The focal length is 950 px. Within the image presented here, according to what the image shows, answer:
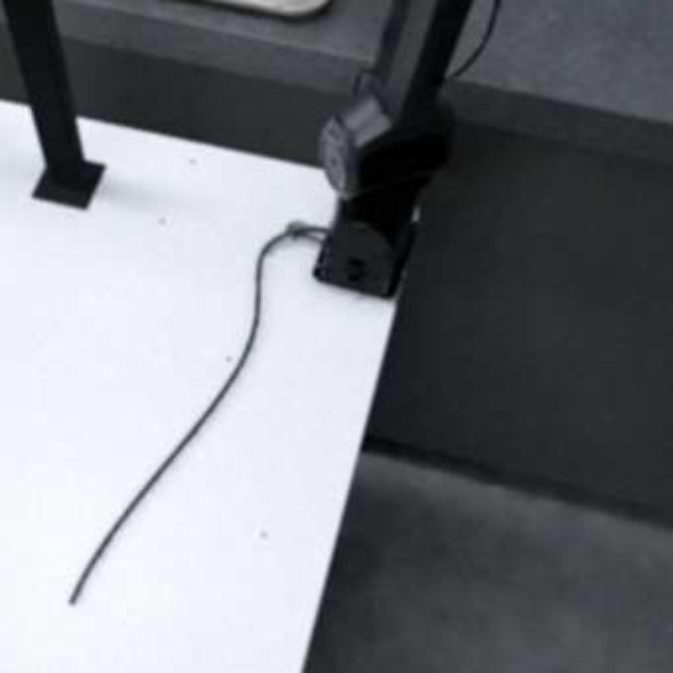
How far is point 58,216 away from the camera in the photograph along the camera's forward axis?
2.999 feet

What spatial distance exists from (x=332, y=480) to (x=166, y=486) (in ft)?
0.455

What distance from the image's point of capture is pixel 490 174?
106.7cm

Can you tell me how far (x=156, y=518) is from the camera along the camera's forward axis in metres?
0.765

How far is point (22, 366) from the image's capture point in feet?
2.708

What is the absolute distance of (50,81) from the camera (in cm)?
80.6

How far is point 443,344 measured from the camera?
134.6cm

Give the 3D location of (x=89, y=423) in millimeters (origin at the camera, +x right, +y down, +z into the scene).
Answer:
(-214, 75, 803)

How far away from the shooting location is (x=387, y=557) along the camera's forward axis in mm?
1577

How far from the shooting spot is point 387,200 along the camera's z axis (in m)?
0.822

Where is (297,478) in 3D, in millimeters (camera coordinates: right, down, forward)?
(-34, 119, 795)

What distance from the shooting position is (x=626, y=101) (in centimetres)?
93.4

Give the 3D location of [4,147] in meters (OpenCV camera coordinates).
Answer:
(-0.341, -0.195, 0.954)
